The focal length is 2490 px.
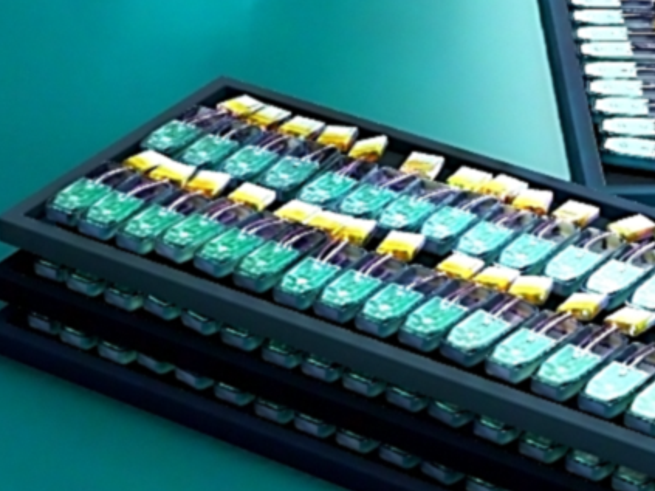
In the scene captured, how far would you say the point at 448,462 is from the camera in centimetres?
97.8

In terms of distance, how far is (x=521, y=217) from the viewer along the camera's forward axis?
3.535 feet

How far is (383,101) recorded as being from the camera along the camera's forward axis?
4.244ft

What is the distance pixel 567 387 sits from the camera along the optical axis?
960 mm

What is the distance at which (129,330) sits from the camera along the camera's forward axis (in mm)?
1052

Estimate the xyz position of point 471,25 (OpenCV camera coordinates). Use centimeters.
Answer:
(7.9, -12.1, 137.0)

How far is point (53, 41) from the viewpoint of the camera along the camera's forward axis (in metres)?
1.360

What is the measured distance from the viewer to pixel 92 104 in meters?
1.295

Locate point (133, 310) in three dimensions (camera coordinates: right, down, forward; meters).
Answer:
(-0.083, 0.028, 1.076)

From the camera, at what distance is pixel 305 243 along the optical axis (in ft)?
3.488

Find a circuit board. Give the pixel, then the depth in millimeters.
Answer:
(629, 149), 1206 millimeters
